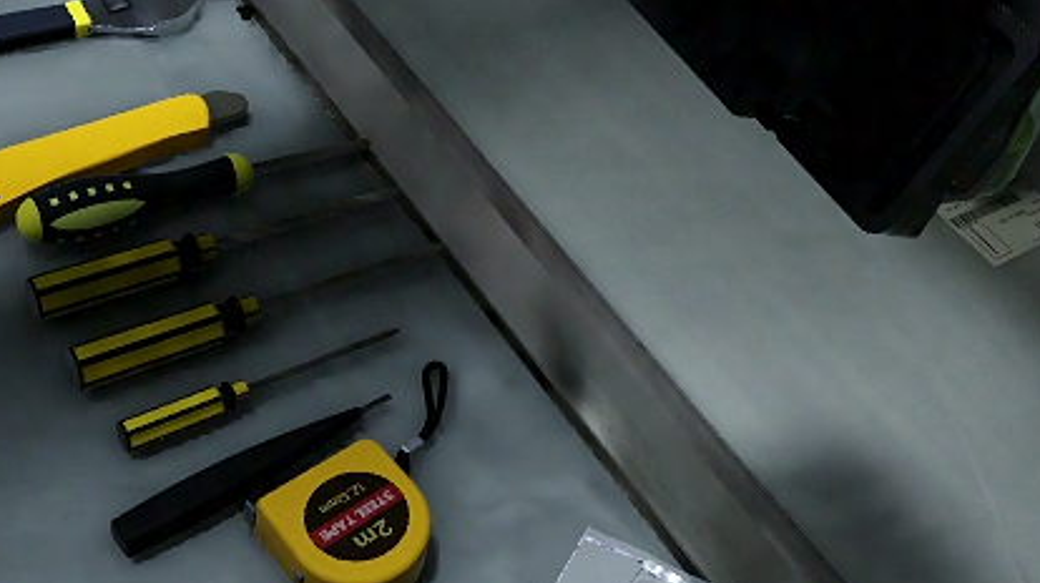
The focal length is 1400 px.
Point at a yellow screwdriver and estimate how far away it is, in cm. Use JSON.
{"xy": [239, 312], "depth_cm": 61.9}
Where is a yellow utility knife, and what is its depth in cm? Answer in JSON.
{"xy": [182, 129], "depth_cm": 69.7}
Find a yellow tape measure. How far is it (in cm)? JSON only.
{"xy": [330, 536], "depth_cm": 54.3}
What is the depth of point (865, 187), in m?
0.28
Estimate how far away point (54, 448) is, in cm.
56.8
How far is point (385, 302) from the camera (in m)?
0.67
